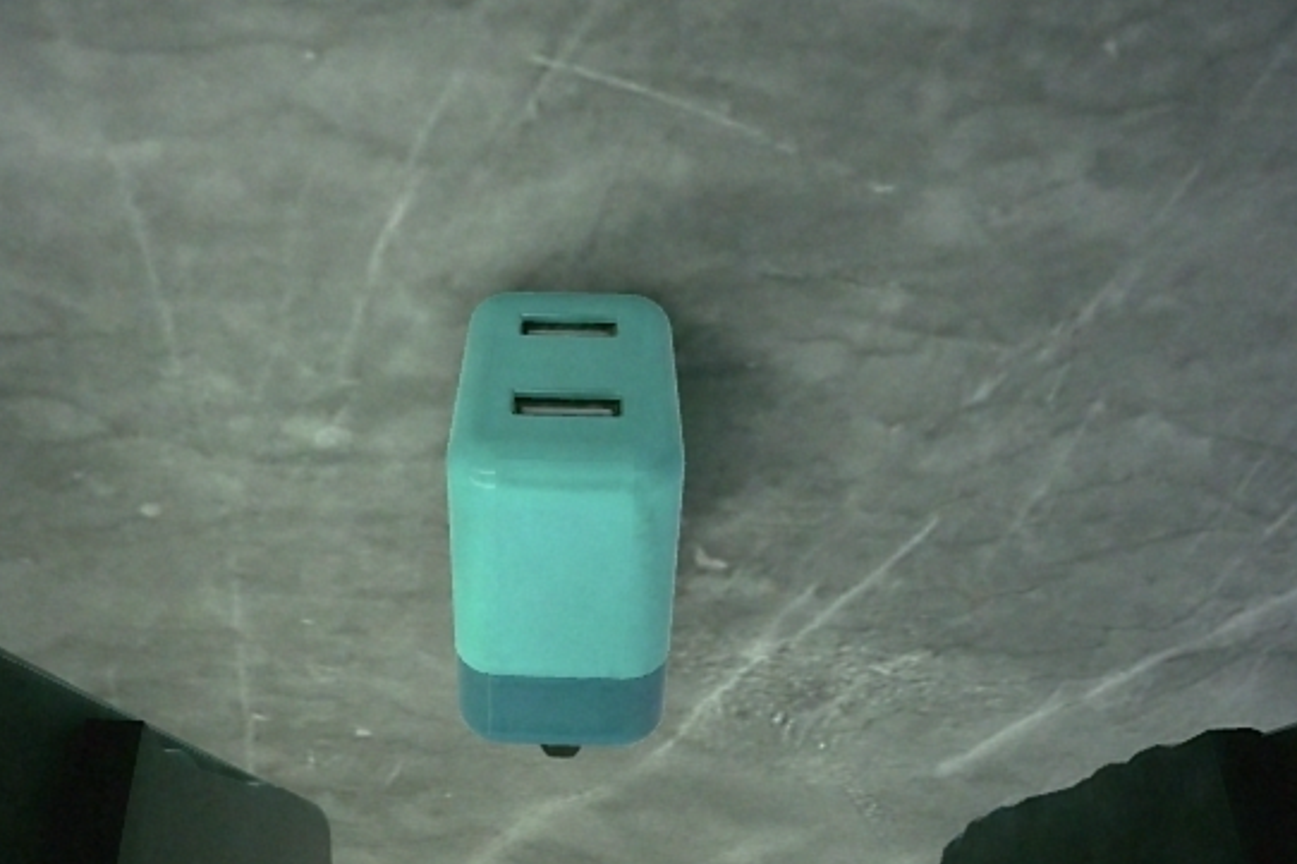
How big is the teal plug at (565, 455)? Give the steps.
Actual size ≈ 5.9 cm
Endpoints: (565, 292), (565, 758)
Size in the image = 758 − 292 = 466 px
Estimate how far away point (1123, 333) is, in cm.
16.7
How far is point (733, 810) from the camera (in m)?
0.22
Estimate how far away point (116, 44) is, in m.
0.15
